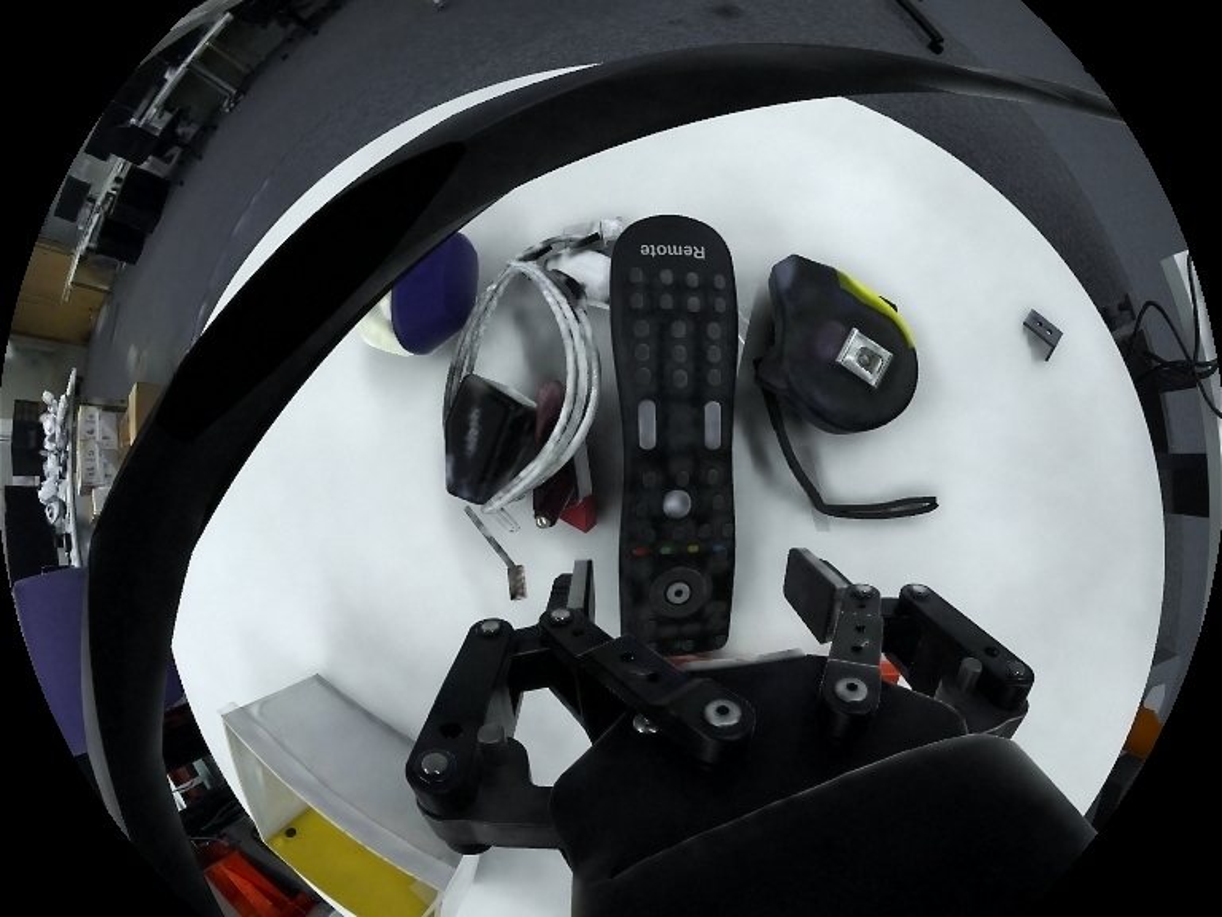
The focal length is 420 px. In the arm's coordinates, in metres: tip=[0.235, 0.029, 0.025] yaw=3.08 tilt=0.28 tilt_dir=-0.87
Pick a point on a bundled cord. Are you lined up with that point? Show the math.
Bundled cord: at (490, 446)
Going straight down, the gripper lands at: (688, 561)
Offset right in the picture ≈ -0.080 m
Offset up in the picture ≈ 0.050 m
Picture right, in the arm's axes = (cos(yaw), sin(yaw)) = (cos(3.08), sin(3.08)) = (-0.998, 0.062)
Picture up, in the arm's axes = (-sin(yaw), cos(yaw)) = (-0.062, -0.998)
Move = offset right · picture right + offset up · picture up = -0.080 · (-0.998, 0.062) + 0.050 · (-0.062, -0.998) = (0.077, -0.055) m
Goal = tip + move = (0.235, 0.029) + (0.077, -0.055) = (0.312, -0.026) m
Length of the move = √(0.077² + (-0.055)²) = 0.095 m
Lined up (within 0.02 m)? 0.095 ≥ 0.02, so no
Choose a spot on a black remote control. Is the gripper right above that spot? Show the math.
Black remote control: at (651, 279)
Going straight down, the gripper lands at: (688, 561)
Offset right in the picture ≈ -0.009 m
Offset up in the picture ≈ 0.112 m
Picture right, in the arm's axes = (cos(yaw), sin(yaw)) = (cos(3.08), sin(3.08)) = (-0.998, 0.062)
Picture up, in the arm's axes = (-sin(yaw), cos(yaw)) = (-0.062, -0.998)
Move = offset right · picture right + offset up · picture up = -0.009 · (-0.998, 0.062) + 0.112 · (-0.062, -0.998) = (0.002, -0.112) m
Goal = tip + move = (0.235, 0.029) + (0.002, -0.112) = (0.237, -0.083) m
Length of the move = √(0.002² + (-0.112)²) = 0.112 m
Lined up (within 0.02 m)? 0.112 ≥ 0.02, so no
